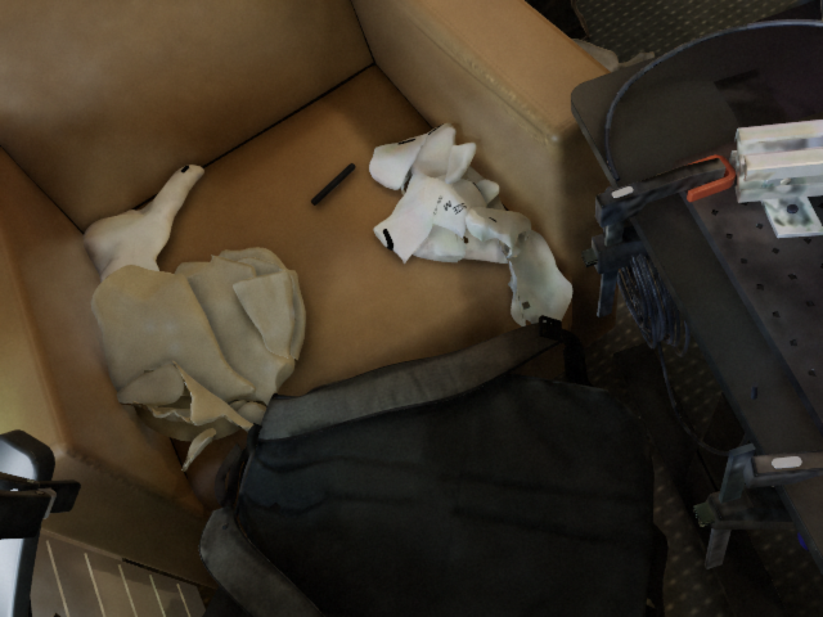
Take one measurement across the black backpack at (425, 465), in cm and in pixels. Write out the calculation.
Physical span ≈ 49.3 cm
Opposite edges: (221, 465), (653, 465)
Span in the image = 653 - 221 = 432 px
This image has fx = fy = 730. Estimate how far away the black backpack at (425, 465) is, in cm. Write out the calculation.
Depth = focal length × physical span / span in the image = 730 × 49.3 / 432 = 83.3 cm
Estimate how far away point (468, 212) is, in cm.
92.2
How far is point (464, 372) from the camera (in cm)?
82.6
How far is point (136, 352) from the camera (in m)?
0.90
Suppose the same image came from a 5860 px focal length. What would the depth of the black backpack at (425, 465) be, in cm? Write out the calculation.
Depth = focal length × physical span / span in the image = 5860 × 49.3 / 432 = 668.7 cm
